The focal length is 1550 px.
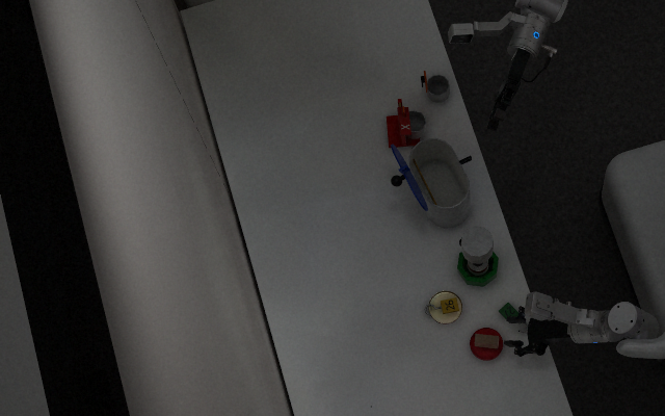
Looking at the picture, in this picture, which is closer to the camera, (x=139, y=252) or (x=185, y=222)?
(x=139, y=252)

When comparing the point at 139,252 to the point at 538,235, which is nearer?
the point at 139,252

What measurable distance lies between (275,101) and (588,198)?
1.004 meters

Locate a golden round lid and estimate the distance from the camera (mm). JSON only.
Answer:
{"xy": [443, 295], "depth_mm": 3004}

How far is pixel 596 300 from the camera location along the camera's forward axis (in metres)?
3.731

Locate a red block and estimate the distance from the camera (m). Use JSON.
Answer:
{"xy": [406, 129], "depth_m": 3.032}

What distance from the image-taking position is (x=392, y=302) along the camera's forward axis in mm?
3011

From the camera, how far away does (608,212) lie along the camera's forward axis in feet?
12.037

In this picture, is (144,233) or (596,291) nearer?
(144,233)

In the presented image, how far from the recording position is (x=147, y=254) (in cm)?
156.2

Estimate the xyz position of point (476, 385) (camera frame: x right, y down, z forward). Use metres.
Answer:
(0.273, 0.337, 2.939)

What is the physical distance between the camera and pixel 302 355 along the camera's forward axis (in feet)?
9.821

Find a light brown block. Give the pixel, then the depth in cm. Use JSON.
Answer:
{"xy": [486, 340], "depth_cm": 292.4}

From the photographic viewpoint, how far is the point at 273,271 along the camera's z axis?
305.6 cm

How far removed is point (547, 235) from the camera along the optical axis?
379.8 cm

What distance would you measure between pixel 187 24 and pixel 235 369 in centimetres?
129.6

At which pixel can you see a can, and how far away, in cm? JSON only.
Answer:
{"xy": [442, 201], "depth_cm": 306.6}

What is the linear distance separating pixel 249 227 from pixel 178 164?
2.910 ft

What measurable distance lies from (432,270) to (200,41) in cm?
70.5

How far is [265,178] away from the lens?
3.125 meters

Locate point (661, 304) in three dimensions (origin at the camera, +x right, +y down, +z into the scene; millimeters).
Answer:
(732, 214, 3441)
